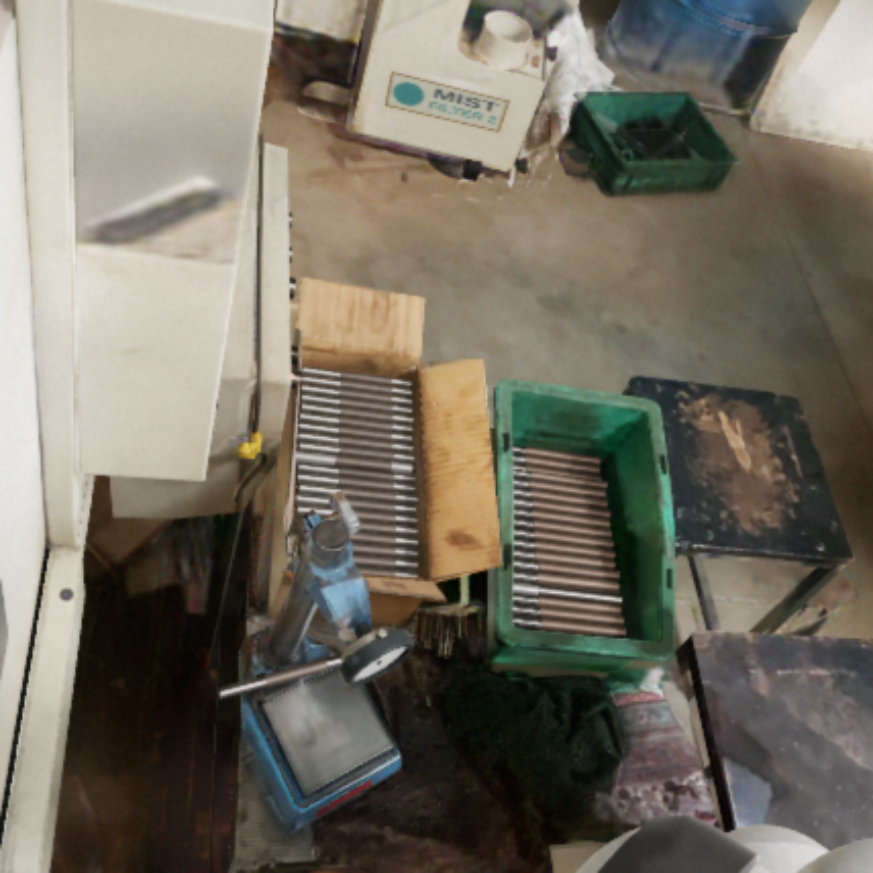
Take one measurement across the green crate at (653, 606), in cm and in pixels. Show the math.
Actual size ≈ 31.3 cm
Edges: (581, 388), (581, 671)
Size in pixels = 671 − 388 = 283 px
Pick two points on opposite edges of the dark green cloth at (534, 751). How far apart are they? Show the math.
Actual size ≈ 13.9 cm
Edges: (527, 811), (543, 677)
Size in pixels = √((543 − 527)² + (811 − 677)²) = 135 px
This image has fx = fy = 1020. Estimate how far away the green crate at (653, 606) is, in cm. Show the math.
Distance = focal length × actual size ÷ size in pixels = 1020 × 31.3 ÷ 283 = 112.8 cm
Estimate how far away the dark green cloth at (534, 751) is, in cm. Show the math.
Distance = focal length × actual size ÷ size in pixels = 1020 × 13.9 ÷ 135 = 105.0 cm
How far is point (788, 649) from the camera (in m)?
1.367
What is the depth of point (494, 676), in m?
1.092
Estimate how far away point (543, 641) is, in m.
1.014
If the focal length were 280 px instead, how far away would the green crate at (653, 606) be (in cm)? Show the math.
Distance = focal length × actual size ÷ size in pixels = 280 × 31.3 ÷ 283 = 31.0 cm
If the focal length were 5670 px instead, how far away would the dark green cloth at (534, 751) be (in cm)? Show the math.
Distance = focal length × actual size ÷ size in pixels = 5670 × 13.9 ÷ 135 = 583.8 cm
